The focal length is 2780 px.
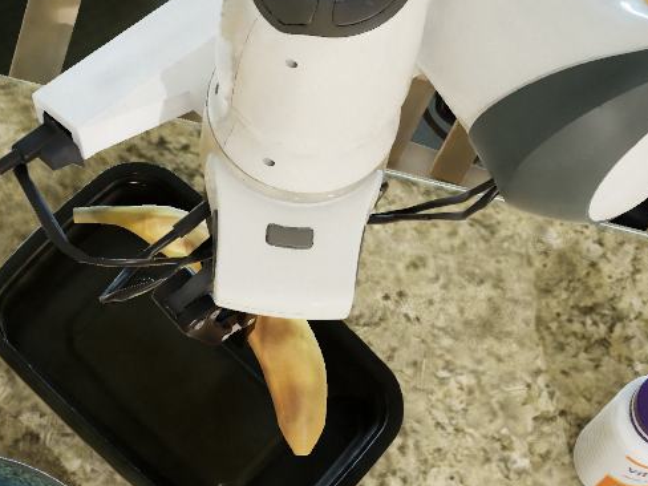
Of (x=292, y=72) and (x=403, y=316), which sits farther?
(x=403, y=316)

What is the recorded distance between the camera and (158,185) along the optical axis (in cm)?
153.3

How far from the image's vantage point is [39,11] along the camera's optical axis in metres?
1.686

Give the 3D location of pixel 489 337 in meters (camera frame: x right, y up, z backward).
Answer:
(0.093, -0.054, -1.581)

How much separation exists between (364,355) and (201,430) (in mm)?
99

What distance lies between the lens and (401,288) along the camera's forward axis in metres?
1.581

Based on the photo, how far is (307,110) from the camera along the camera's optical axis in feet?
3.883

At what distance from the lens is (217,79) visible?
4.117ft

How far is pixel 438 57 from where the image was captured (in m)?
1.215

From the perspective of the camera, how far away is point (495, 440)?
5.117ft

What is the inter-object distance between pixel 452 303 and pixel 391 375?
0.288 feet

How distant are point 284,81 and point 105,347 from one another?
392 millimetres

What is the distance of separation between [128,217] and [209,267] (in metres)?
0.112

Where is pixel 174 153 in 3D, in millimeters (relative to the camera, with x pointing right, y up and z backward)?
(-85, 51, -1582)

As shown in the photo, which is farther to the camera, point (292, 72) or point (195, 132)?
point (195, 132)

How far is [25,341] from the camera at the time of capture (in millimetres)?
1521
